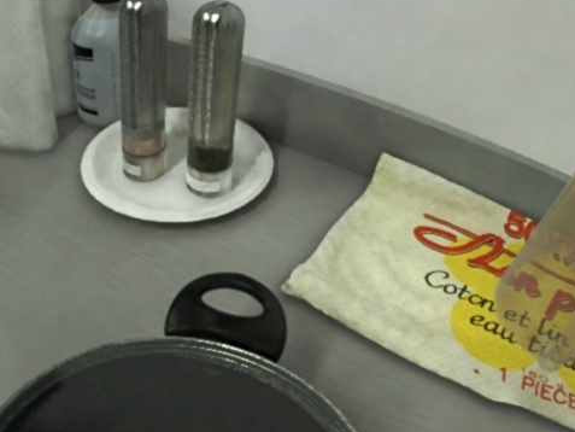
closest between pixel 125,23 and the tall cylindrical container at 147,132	Pixel 125,23
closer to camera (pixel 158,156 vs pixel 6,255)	Pixel 6,255
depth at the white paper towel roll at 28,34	52.0 centimeters
